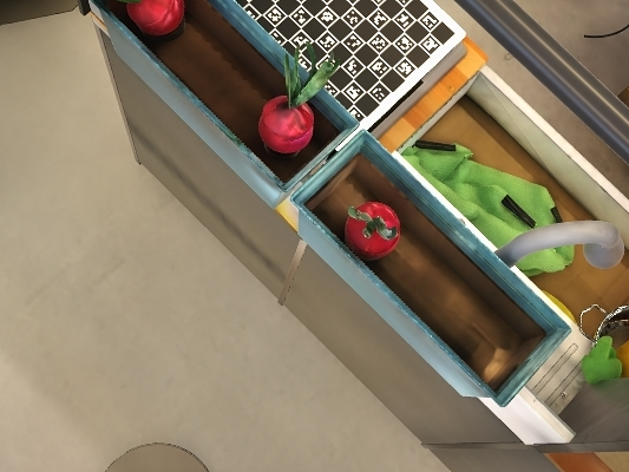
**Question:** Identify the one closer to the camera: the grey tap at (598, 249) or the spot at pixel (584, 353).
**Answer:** The grey tap at (598, 249)

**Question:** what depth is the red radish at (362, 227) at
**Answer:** 78.9 centimetres

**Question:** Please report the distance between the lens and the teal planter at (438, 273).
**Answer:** 84.7 centimetres

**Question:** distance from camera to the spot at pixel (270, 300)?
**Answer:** 150.8 centimetres

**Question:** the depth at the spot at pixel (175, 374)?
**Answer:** 146.4 centimetres

